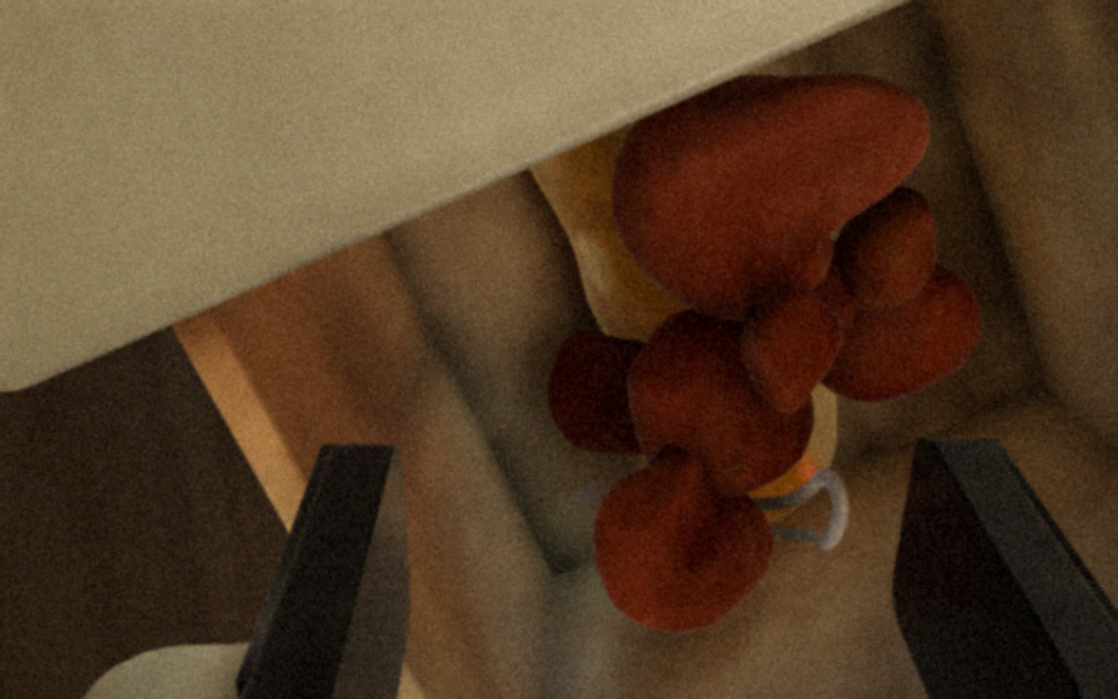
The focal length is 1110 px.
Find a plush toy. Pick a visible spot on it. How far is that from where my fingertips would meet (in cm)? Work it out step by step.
Where the fingertips would meet: at (653, 507), depth ≈ 11.7 cm
Plush toy: at (753, 151), depth ≈ 13.7 cm
Ahead = object depth - fingertip depth = 13.7 - 11.7 = 2.0 cm
Right of the fingertips ≈ 1.4 cm
Down from the fingertips ≈ -4.1 cm
Total distance = sqrt(ahead^2 + right^2 + down^2) = sqrt(2.0^2 + 1.4^2 + (-4.1)^2) = 4.8 cm
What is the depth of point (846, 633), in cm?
16.9
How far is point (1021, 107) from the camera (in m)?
0.162
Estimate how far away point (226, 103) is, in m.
0.104
